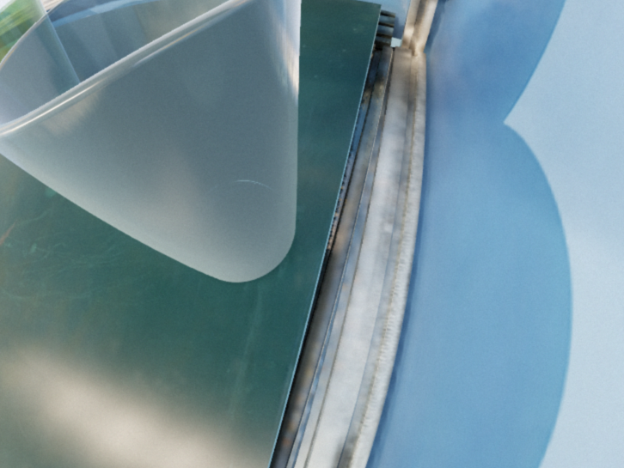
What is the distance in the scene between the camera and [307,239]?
167 mm

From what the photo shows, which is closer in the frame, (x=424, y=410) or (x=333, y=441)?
(x=424, y=410)

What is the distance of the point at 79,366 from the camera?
0.448 feet

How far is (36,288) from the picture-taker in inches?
6.08

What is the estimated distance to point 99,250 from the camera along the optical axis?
165 mm

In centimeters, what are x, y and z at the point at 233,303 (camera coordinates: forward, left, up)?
(15.4, 4.3, -3.8)

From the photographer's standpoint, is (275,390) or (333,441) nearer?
(275,390)

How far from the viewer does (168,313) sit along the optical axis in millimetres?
151

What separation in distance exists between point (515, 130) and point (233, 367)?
0.178 meters

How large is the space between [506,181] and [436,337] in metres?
0.091

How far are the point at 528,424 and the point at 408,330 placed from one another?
0.144 m

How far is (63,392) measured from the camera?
5.07 inches

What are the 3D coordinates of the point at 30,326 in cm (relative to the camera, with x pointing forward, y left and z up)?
(14.3, 21.3, -7.1)

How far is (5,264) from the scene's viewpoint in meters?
0.161

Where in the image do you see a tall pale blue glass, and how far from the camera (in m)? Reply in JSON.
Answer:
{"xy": [192, 167], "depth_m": 0.051}

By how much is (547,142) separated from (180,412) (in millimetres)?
209

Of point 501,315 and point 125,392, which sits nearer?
point 501,315

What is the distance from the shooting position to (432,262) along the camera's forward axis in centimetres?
18.7
